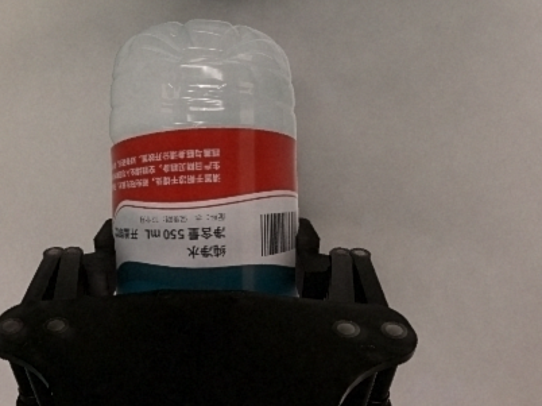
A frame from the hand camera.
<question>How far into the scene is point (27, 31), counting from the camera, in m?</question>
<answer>approximately 0.239 m</answer>
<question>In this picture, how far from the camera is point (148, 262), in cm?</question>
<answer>approximately 10.8 cm</answer>
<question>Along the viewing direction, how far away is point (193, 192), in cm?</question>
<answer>approximately 10.6 cm</answer>
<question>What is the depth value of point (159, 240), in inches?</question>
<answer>approximately 4.2 in</answer>
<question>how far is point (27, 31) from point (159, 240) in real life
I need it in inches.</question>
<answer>approximately 9.7 in</answer>
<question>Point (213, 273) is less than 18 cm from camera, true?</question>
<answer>yes</answer>
